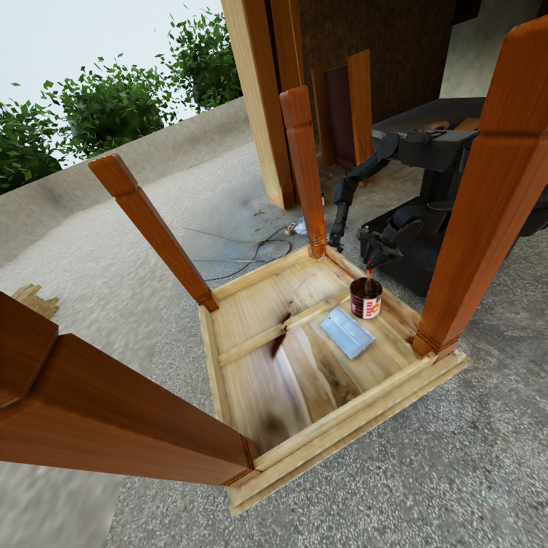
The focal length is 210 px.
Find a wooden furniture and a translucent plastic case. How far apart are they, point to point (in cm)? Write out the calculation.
Wooden furniture: at (354, 113), depth ≈ 182.2 cm
Translucent plastic case: at (336, 325), depth ≈ 77.8 cm
Offset across the image ≈ 168.8 cm
Depth offset = 182.2 - 77.8 = 104.4 cm
Distance = √(offset across the image² + depth offset²) = √(168.8² + 104.4²) = 198.5 cm
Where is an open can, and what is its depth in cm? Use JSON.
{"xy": [366, 310], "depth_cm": 75.3}
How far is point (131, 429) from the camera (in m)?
0.224
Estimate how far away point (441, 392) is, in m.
0.879
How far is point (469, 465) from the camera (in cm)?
71.7
